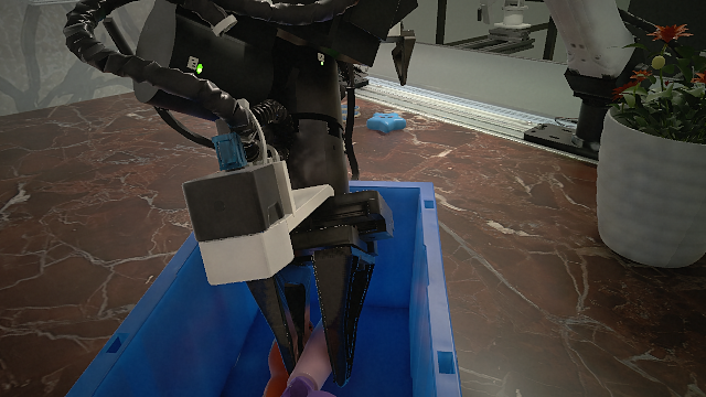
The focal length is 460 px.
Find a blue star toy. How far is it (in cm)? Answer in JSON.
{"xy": [383, 120], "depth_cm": 75.1}
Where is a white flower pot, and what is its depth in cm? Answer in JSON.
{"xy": [672, 163], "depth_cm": 36.2}
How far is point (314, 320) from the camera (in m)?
0.364
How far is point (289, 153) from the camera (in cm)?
27.3
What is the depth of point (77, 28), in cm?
17.3
